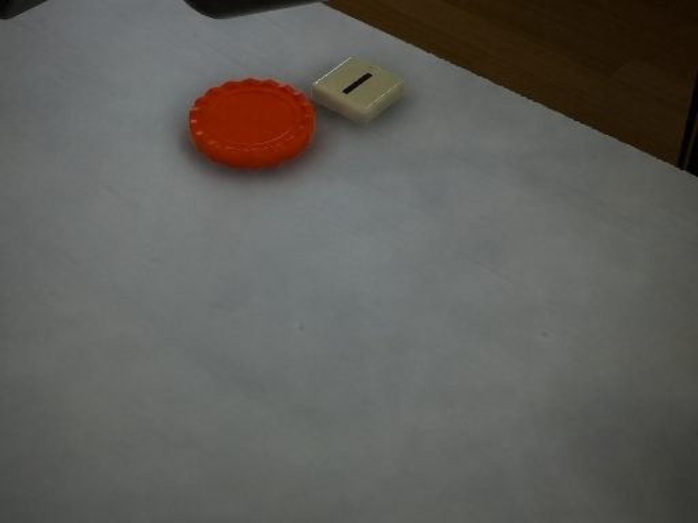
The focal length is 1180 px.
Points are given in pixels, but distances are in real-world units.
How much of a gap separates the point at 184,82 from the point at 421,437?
0.134 meters

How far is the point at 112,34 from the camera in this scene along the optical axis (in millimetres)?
340

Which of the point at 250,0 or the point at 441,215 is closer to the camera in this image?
the point at 250,0

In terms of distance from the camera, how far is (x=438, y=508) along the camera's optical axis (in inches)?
9.00

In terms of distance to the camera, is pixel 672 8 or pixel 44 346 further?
pixel 672 8

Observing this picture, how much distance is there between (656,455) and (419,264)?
0.070 meters

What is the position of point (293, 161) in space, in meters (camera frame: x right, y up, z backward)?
(-0.014, 0.025, -0.301)

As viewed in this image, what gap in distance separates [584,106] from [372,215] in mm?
1107

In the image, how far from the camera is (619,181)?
29.8 centimetres

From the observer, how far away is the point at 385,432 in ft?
0.792

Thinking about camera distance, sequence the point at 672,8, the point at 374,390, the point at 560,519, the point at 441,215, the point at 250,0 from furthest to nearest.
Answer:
the point at 672,8 > the point at 441,215 > the point at 374,390 > the point at 560,519 > the point at 250,0

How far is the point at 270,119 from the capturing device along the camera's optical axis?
306 mm

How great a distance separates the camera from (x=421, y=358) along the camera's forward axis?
0.255 meters

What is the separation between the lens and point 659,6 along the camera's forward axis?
4.930ft

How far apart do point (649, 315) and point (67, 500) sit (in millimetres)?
132

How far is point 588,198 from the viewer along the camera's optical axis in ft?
0.962

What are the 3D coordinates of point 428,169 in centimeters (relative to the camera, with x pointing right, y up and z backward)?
(2.0, 2.3, -30.0)

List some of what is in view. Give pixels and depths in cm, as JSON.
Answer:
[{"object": "red disc", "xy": [284, 116], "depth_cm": 30.7}]
